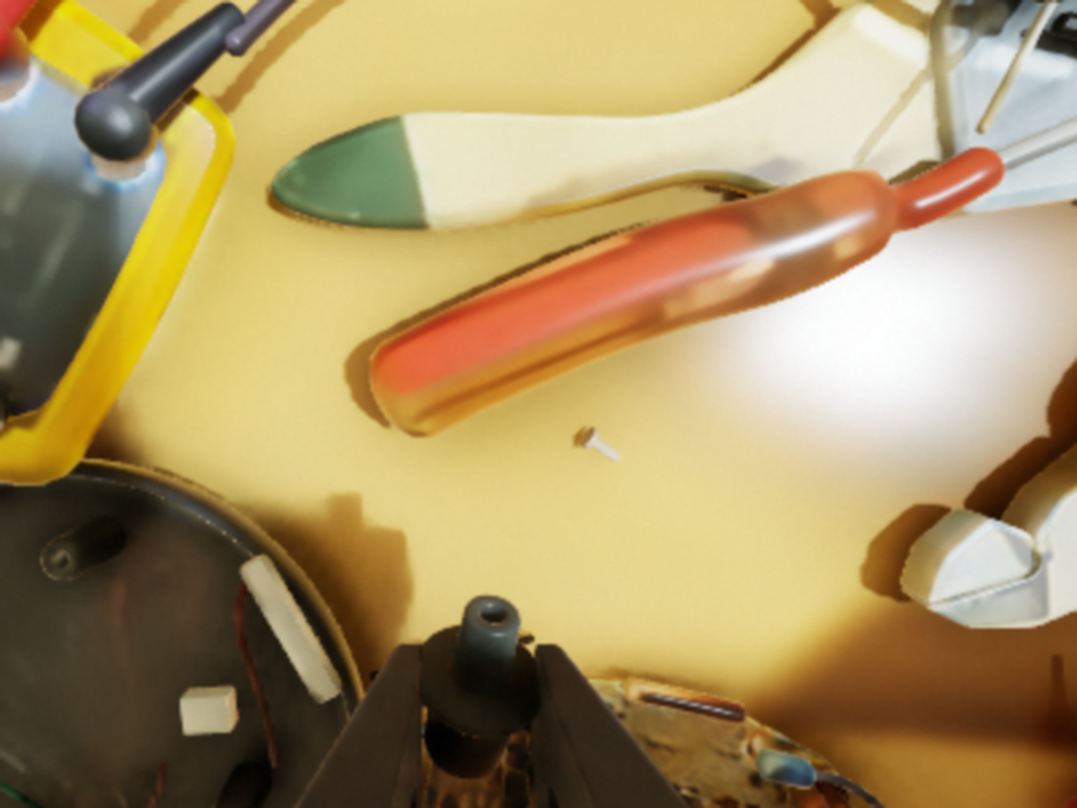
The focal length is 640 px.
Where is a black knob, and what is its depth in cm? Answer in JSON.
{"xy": [468, 688], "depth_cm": 7.3}
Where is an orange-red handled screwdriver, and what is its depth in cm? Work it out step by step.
Position in the image: (688, 285)
Endpoints: (787, 185), (825, 281)
Apparent size = √((825 - 787)² + (281 - 185)²) = 103 px
Actual size ≈ 1.7 cm
Distance = focal length × actual size / apparent size = 640 × 1.7 / 103 = 10.6 cm
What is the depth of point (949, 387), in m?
0.12
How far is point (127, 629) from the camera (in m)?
0.13
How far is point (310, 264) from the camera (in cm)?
12.5
